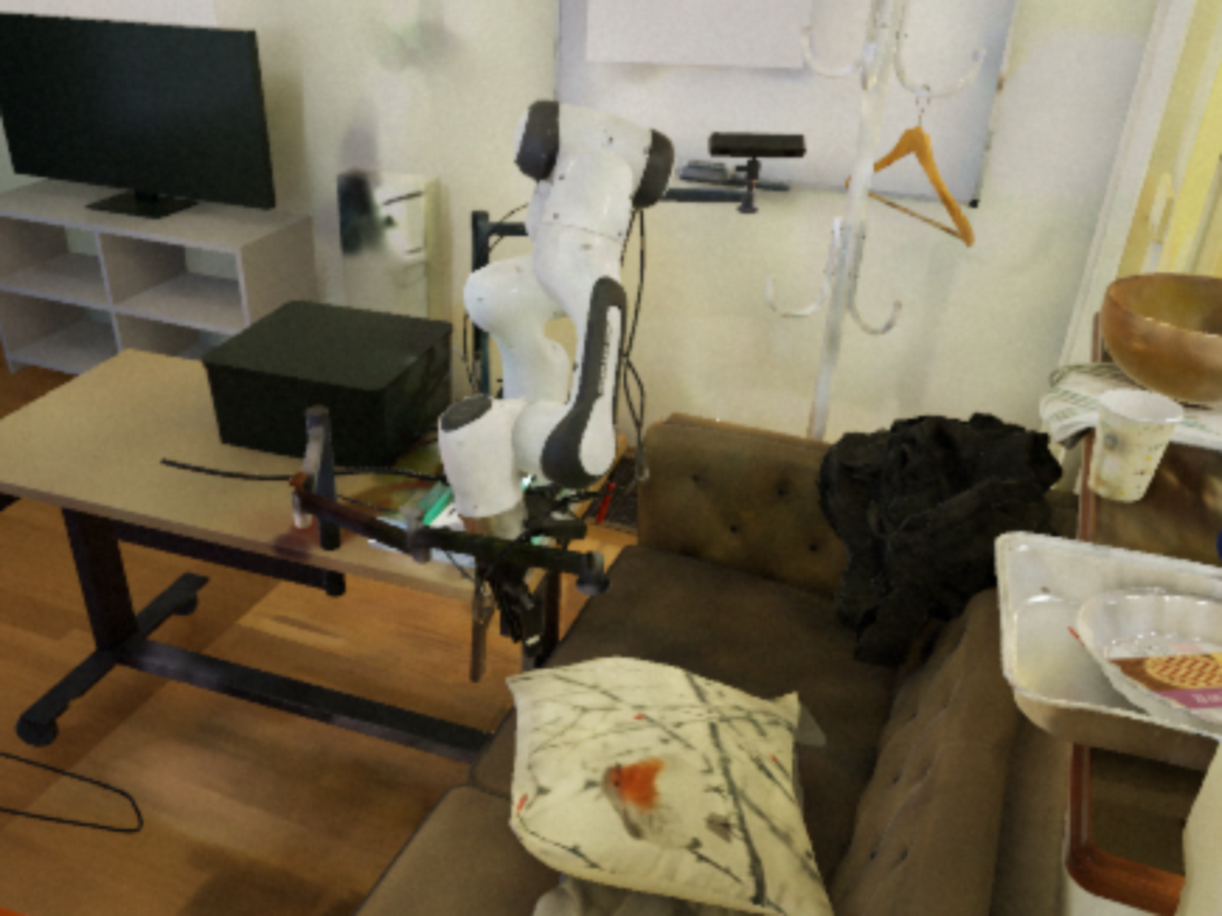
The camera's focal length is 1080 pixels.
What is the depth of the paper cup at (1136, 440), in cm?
130.8
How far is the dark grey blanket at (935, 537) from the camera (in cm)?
188.2
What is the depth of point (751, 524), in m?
2.215
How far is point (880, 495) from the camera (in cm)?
202.3
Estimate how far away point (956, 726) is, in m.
1.474
